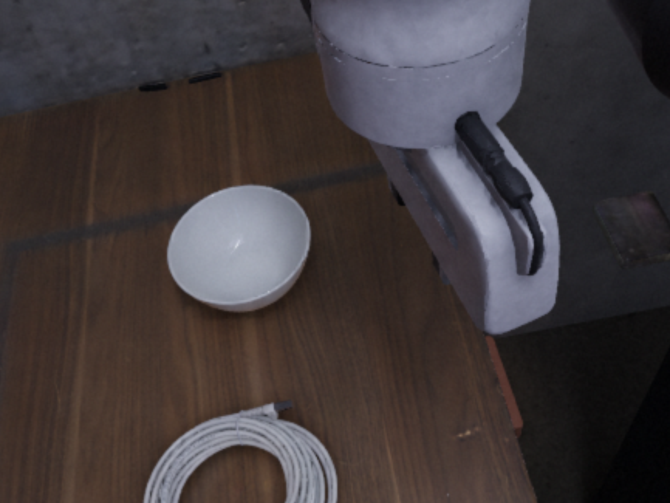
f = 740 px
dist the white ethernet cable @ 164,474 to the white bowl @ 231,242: 24.9 cm
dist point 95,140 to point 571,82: 66.9 cm
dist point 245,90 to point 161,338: 35.6 cm
